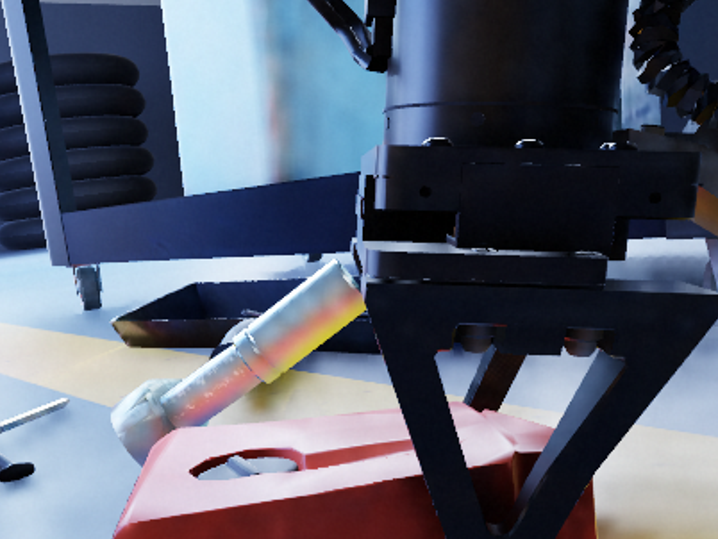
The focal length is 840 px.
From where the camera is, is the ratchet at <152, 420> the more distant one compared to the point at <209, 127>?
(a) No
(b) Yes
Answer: a
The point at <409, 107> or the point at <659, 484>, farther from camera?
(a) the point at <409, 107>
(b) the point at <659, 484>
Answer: b
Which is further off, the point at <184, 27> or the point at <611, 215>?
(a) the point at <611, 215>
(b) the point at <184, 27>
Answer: b
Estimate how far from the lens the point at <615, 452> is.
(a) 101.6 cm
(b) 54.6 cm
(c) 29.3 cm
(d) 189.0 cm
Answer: c
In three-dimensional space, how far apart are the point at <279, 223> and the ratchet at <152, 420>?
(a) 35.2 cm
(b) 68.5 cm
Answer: a
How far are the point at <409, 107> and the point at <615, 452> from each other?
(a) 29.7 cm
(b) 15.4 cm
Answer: b
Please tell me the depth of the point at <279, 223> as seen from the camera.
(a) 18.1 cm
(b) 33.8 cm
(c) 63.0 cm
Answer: c
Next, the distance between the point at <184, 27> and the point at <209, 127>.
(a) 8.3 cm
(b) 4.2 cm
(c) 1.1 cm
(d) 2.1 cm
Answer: a
